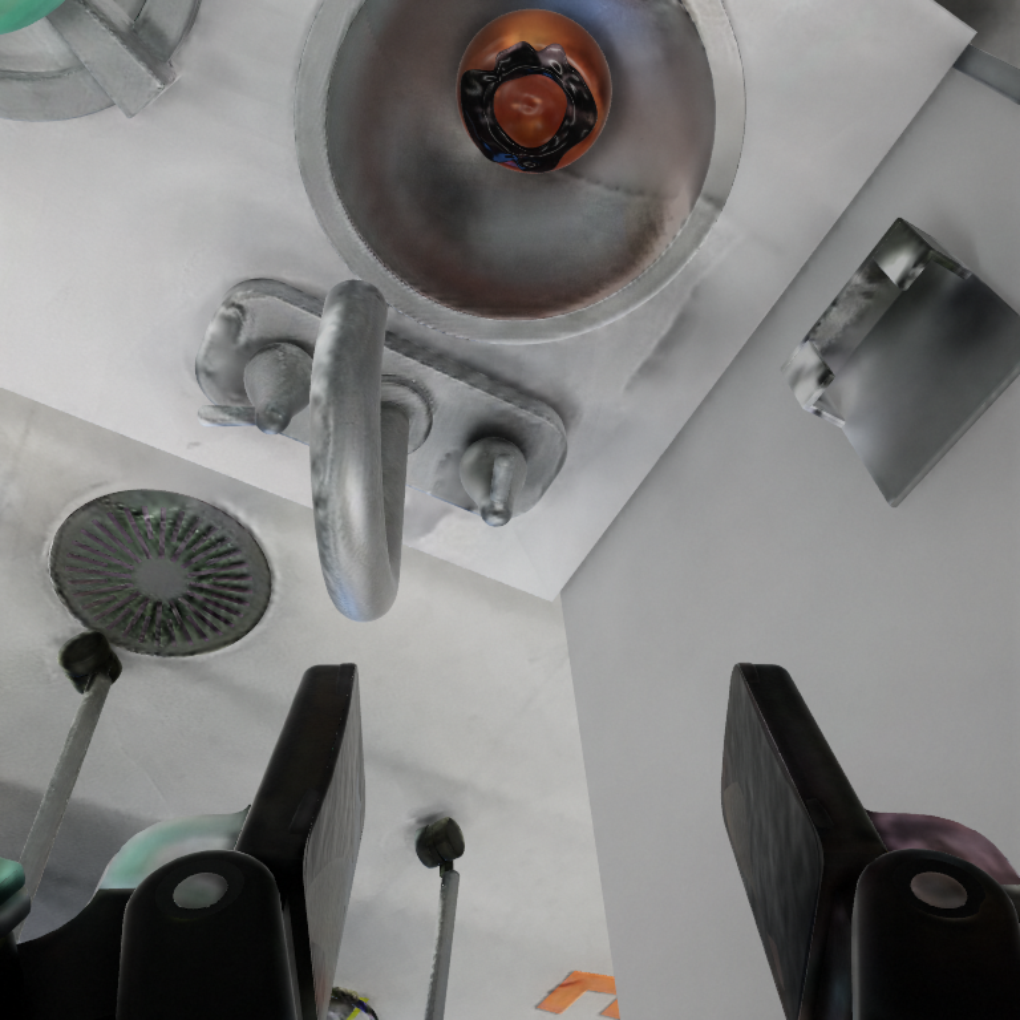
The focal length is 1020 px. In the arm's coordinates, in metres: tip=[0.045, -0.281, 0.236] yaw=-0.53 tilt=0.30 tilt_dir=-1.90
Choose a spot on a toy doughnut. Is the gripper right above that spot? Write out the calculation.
Toy doughnut: pixel (551, 60)
Spot straight below the gripper: (469, 85)
Offset right in the picture ≈ 0.031 m
Offset up in the picture ≈ 0.010 m
Picture right, in the arm's axes = (cos(yaw), sin(yaw)) = (cos(-0.53), sin(-0.53)) = (0.863, -0.506)
Picture up, in the arm's axes = (-sin(yaw), cos(yaw)) = (0.506, 0.863)
Move = offset right × picture right + offset up × picture up = 0.031 × (0.863, -0.506) + 0.010 × (0.506, 0.863) = (0.032, -0.007) m
New position = tip + move = (0.045, -0.281) + (0.032, -0.007) = (0.077, -0.288) m
Distance to move = √(0.032² + (-0.007)²) = 0.033 m
Lined up (within 0.02 m)? 0.033 ≥ 0.02, so no
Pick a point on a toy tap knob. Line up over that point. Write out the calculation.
Toy tap knob: pixel (264, 372)
Spot straight below the gripper: (469, 85)
Offset right in the picture ≈ -0.081 m
Offset up in the picture ≈ -0.087 m
Picture right, in the arm's axes = (cos(yaw), sin(yaw)) = (cos(-0.53), sin(-0.53)) = (0.863, -0.506)
Picture up, in the arm's axes = (-sin(yaw), cos(yaw)) = (0.506, 0.863)
Move = offset right × picture right + offset up × picture up = -0.081 × (0.863, -0.506) + (-0.087) × (0.506, 0.863) = (-0.114, -0.034) m
New position = tip + move = (0.045, -0.281) + (-0.114, -0.034) = (-0.069, -0.315) m
Distance to move = √((-0.114)² + (-0.034)²) = 0.119 m
Already lined up (within 0.02 m)? 0.119 ≥ 0.02, so no
